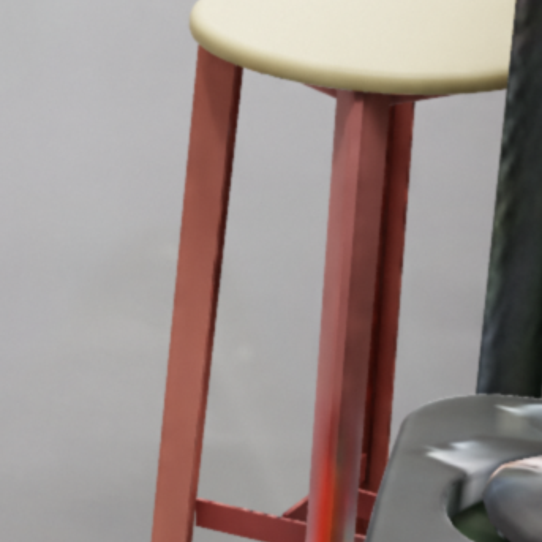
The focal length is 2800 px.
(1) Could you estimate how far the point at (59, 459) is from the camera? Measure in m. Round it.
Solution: 3.1 metres
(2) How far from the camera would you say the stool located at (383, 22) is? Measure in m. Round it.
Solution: 2.4 metres
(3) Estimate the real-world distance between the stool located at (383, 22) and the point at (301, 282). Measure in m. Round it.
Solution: 1.3 metres
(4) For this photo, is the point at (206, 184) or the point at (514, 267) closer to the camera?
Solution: The point at (514, 267)
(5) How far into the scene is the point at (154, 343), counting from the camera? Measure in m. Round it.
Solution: 3.5 metres
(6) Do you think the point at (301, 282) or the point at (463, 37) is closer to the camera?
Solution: The point at (463, 37)
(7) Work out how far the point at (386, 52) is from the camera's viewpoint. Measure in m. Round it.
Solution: 2.3 metres
